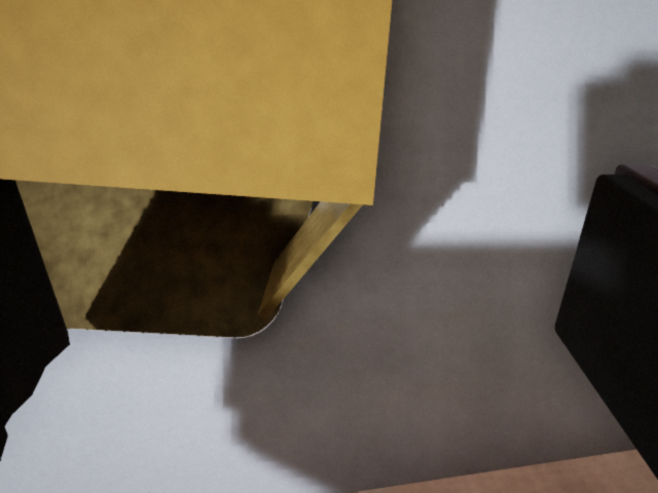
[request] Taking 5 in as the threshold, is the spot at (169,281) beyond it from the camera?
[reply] no
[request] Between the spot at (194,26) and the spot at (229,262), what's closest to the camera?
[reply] the spot at (194,26)
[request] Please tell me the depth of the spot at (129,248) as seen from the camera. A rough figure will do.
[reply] 3 in
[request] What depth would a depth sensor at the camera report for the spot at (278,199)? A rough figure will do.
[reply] 4 in
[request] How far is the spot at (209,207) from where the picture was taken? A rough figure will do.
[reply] 3 in
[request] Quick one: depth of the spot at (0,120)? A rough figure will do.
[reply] 2 in
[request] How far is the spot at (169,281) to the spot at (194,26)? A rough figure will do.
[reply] 2 in
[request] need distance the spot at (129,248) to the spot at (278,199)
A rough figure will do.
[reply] 1 in
